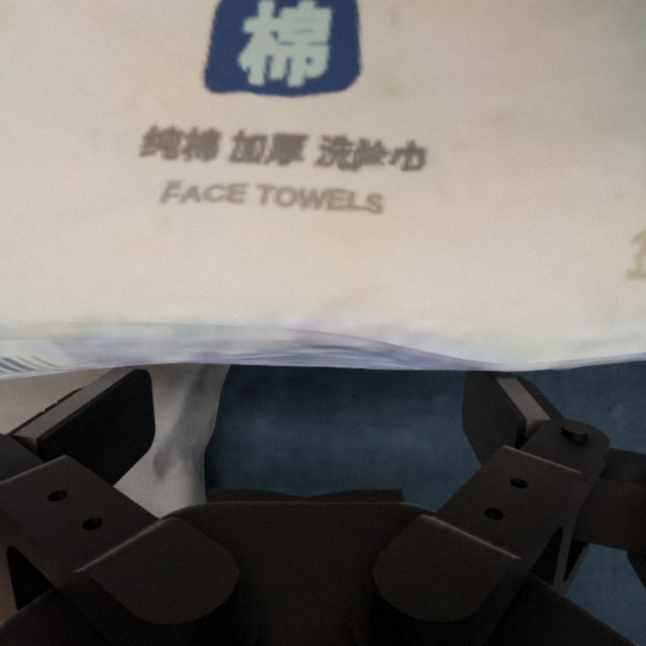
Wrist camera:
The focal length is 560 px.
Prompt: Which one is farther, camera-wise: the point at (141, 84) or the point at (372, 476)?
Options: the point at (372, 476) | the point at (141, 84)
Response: the point at (372, 476)

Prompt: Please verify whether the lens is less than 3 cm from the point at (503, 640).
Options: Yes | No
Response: No

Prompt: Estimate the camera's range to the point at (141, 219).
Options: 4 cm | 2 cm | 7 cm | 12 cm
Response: 12 cm

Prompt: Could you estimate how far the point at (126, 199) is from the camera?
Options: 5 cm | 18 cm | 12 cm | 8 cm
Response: 12 cm

